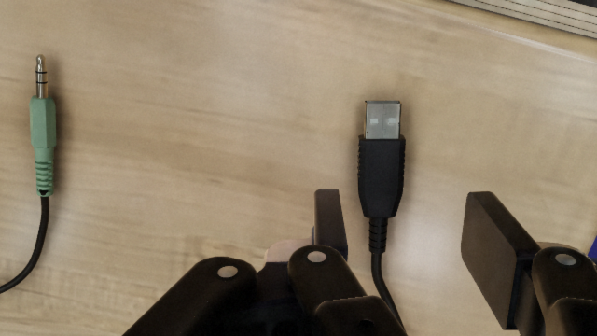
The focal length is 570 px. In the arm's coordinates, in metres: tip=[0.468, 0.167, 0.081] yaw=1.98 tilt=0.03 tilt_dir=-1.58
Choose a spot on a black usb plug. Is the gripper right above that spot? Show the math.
Black usb plug: at (390, 166)
Going straight down, the gripper lands at: (385, 175)
Error right in the picture ≈ 0.002 m
Error up in the picture ≈ 0.004 m
Picture right, in the arm's axes = (cos(yaw), sin(yaw)) = (cos(1.98), sin(1.98)) = (-0.398, 0.917)
Picture up, in the arm's axes = (-sin(yaw), cos(yaw)) = (-0.917, -0.398)
Move = error right × picture right + error up × picture up = 0.002 × (-0.398, 0.917) + 0.004 × (-0.917, -0.398) = (-0.004, 0.000) m
Target = tip + move = (0.468, 0.167) + (-0.004, 0.000) = (0.464, 0.167) m
Length of the move = √((-0.004)² + 0.000²) = 0.004 m
Lined up (within 0.02 m)? 0.004 < 0.02, so yes
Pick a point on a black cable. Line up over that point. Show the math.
Black cable: at (44, 200)
Going straight down, the gripper lands at: (385, 175)
Error right in the picture ≈ -0.123 m
Error up in the picture ≈ -0.012 m
Picture right, in the arm's axes = (cos(yaw), sin(yaw)) = (cos(1.98), sin(1.98)) = (-0.398, 0.917)
Picture up, in the arm's axes = (-sin(yaw), cos(yaw)) = (-0.917, -0.398)
Move = error right × picture right + error up × picture up = -0.123 × (-0.398, 0.917) + (-0.012) × (-0.917, -0.398) = (0.060, -0.108) m
Target = tip + move = (0.468, 0.167) + (0.060, -0.108) = (0.528, 0.059) m
Length of the move = √(0.060² + (-0.108)²) = 0.124 m
Lined up before the move (within 0.02 m)? 0.124 ≥ 0.02, so no
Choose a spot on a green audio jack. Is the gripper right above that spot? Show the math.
Green audio jack: at (39, 137)
Going straight down, the gripper lands at: (385, 175)
Error right in the picture ≈ -0.120 m
Error up in the picture ≈ 0.012 m
Picture right, in the arm's axes = (cos(yaw), sin(yaw)) = (cos(1.98), sin(1.98)) = (-0.398, 0.917)
Picture up, in the arm's axes = (-sin(yaw), cos(yaw)) = (-0.917, -0.398)
Move = error right × picture right + error up × picture up = -0.120 × (-0.398, 0.917) + 0.012 × (-0.917, -0.398) = (0.037, -0.115) m
Target = tip + move = (0.468, 0.167) + (0.037, -0.115) = (0.505, 0.052) m
Length of the move = √(0.037² + (-0.115)²) = 0.121 m
Lined up (within 0.02 m)? 0.121 ≥ 0.02, so no
